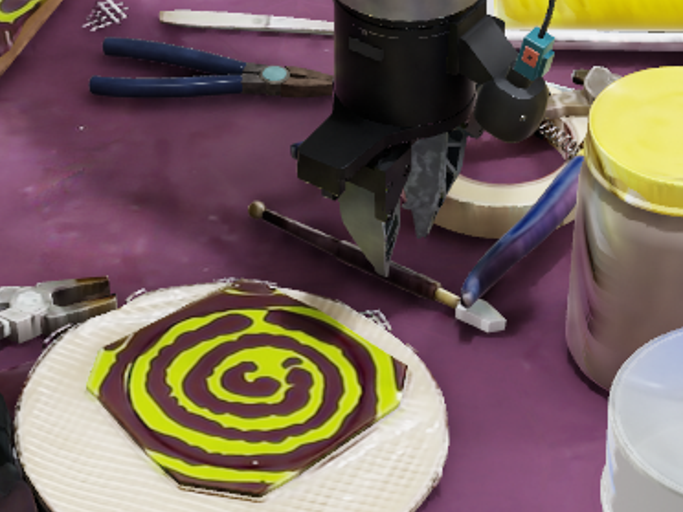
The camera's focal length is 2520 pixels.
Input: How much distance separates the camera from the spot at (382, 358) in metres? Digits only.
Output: 1.21
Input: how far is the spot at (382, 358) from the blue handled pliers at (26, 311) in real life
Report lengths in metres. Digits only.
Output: 0.17
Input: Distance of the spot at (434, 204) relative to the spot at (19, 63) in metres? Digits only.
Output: 0.29
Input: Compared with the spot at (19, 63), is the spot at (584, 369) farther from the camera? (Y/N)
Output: N
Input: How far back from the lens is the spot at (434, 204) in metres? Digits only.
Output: 1.24
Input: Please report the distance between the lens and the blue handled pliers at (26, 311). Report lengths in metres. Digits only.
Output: 1.22
